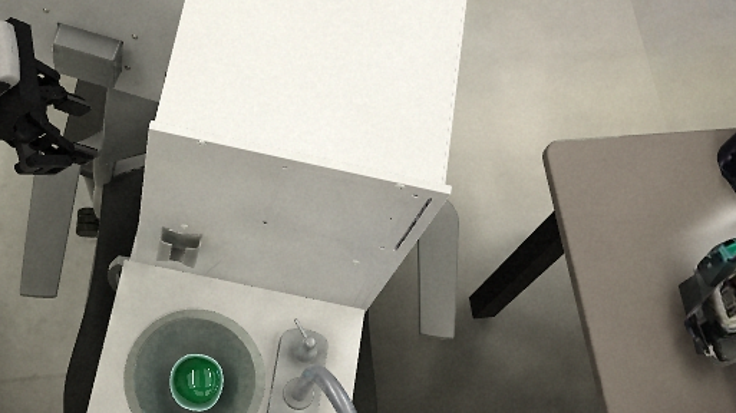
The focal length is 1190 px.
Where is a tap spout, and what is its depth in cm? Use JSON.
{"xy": [302, 387], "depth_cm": 132.5}
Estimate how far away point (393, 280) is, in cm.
241.5
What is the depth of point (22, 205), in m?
2.363
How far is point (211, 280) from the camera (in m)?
1.446
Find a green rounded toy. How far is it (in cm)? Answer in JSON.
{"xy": [190, 376], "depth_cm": 139.5}
